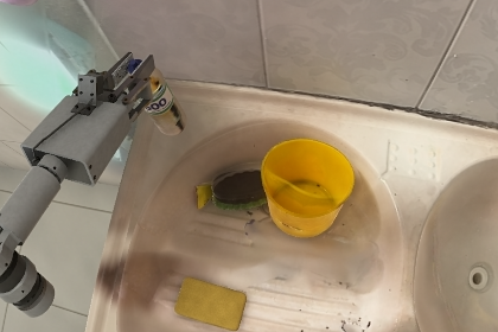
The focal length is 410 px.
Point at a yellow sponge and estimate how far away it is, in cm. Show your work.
Position in the image: (230, 311)
Edges: (179, 294), (243, 313)
Size in the image = sqrt((243 - 179)^2 + (313 - 294)^2) = 67 px
Real size: about 11.6 cm
Distance = focal length * real size / size in the image = 410 * 11.6 / 67 = 71.0 cm
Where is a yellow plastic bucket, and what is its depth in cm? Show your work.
Position in the image: (314, 183)
Edges: (307, 139), (307, 236)
Size in the image = 236 - 139 = 97 px
Real size: about 17.7 cm
Distance = focal length * real size / size in the image = 410 * 17.7 / 97 = 74.8 cm
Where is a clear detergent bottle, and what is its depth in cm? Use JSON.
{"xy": [171, 122], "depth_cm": 66.1}
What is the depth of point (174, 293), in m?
0.702
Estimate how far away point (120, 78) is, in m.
0.530
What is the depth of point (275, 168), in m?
0.750
